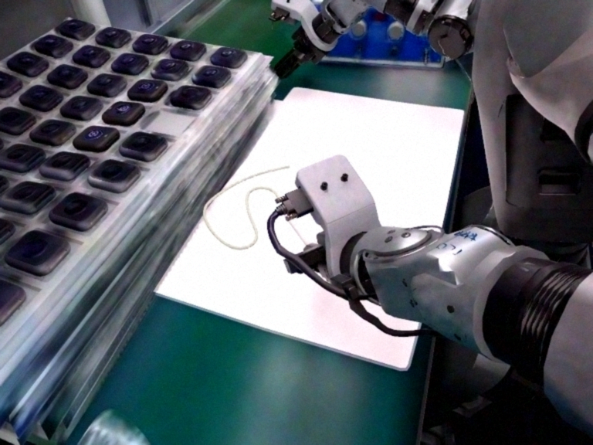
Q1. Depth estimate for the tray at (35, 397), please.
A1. 356mm

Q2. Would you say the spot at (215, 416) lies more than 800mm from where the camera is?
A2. no

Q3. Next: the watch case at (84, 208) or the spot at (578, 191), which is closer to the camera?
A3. the spot at (578, 191)

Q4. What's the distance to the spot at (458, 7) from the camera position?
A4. 558mm

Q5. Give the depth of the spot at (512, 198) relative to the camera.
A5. 390mm

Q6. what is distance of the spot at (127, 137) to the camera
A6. 524mm

